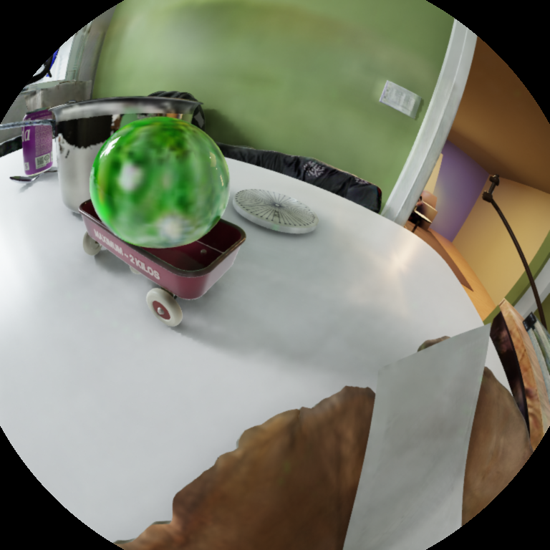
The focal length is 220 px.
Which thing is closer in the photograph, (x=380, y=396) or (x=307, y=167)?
(x=380, y=396)

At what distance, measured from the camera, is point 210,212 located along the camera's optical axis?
7.7 cm

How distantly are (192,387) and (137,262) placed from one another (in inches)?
2.36

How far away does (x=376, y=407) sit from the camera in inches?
1.33

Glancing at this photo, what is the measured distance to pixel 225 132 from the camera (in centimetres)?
90.2

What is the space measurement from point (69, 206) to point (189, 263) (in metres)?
0.17

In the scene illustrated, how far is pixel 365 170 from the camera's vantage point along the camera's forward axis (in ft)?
2.76

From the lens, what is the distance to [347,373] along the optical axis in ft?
0.36

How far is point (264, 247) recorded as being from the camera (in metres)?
0.18

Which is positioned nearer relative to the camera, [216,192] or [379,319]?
[216,192]

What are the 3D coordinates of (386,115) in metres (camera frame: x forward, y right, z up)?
(0.673, 0.485, 0.695)

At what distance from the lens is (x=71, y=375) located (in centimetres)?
6.0

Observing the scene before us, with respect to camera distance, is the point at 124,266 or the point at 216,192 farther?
the point at 124,266

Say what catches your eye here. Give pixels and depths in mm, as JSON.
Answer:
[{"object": "round white coaster", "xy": [298, 220], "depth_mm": 225}, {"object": "green ball", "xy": [158, 164], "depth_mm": 55}, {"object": "white paper strip", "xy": [432, 441], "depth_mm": 40}]

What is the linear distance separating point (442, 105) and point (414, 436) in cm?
113.6

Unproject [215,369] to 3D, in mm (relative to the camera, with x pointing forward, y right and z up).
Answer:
(92, -28, -44)

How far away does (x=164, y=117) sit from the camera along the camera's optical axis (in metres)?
0.06

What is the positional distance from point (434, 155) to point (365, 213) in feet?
2.34
